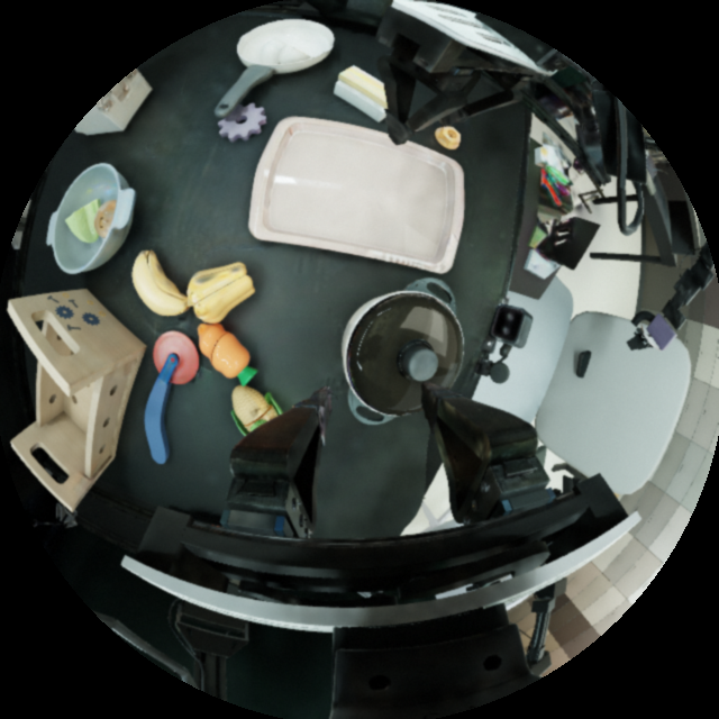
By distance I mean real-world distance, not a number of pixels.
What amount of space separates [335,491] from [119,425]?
31.4 centimetres

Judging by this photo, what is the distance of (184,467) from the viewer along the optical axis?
0.261 m

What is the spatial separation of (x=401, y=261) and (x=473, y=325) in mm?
126

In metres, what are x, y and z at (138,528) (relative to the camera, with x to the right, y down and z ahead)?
(-0.421, 0.323, 0.271)

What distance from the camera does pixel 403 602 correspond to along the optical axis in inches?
15.69

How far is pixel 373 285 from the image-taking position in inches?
9.98

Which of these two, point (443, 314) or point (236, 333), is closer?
point (443, 314)

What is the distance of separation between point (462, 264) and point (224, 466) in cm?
38.6

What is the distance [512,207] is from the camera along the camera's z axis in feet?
0.851

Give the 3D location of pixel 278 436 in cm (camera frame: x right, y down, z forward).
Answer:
(-2.8, 2.6, 8.0)

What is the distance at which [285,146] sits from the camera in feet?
0.617

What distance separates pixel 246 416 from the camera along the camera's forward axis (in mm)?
227

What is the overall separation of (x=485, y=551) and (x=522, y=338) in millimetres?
281

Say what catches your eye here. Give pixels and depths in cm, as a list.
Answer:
- toy bell pepper [212,311]: 18.3 cm
- blue bowl [107,248]: 13.9 cm
- light brown toy toolbox [92,348]: 13.7 cm
- pink tray [330,189]: 21.3 cm
- white pan [220,109]: 13.2 cm
- dark pot lid [385,370]: 20.5 cm

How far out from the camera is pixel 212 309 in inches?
7.18

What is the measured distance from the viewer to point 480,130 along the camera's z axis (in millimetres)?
219

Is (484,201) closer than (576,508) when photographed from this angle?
No

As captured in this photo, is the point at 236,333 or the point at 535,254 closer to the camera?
the point at 236,333
